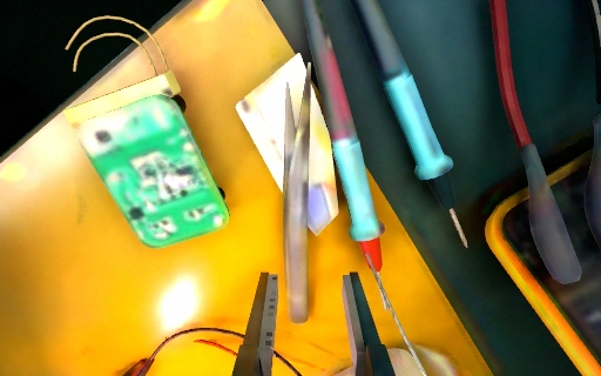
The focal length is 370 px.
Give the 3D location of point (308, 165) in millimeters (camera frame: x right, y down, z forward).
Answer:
(3, -10, 163)

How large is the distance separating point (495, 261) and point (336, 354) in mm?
102

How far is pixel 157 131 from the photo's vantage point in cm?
14.2

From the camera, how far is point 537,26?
153 millimetres

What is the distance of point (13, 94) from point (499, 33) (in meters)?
0.97

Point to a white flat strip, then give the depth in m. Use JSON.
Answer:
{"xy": [261, 126], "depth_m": 0.163}

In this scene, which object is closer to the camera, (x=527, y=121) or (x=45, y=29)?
(x=527, y=121)

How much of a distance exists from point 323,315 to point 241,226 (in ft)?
0.23

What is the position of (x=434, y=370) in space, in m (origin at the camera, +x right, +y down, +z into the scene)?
(0.079, 0.108, 0.220)

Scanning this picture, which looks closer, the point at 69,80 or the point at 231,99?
the point at 231,99

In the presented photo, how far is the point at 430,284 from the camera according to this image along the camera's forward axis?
19.7 cm

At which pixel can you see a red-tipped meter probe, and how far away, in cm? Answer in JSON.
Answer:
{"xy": [359, 229], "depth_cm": 16.7}

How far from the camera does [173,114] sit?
14.0 cm

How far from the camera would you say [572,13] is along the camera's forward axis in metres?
0.15

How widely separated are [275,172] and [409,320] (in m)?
0.11

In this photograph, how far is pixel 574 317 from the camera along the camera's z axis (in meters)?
0.14

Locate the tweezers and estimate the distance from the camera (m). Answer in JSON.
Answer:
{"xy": [298, 175], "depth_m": 0.165}

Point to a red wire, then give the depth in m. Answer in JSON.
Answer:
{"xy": [498, 7], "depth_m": 0.141}

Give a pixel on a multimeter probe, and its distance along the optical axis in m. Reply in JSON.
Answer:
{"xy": [407, 118], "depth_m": 0.154}

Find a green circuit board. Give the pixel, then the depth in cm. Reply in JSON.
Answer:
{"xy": [142, 148], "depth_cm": 14.5}

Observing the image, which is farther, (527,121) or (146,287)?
(146,287)

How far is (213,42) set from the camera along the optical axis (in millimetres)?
153

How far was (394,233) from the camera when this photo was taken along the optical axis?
186 millimetres
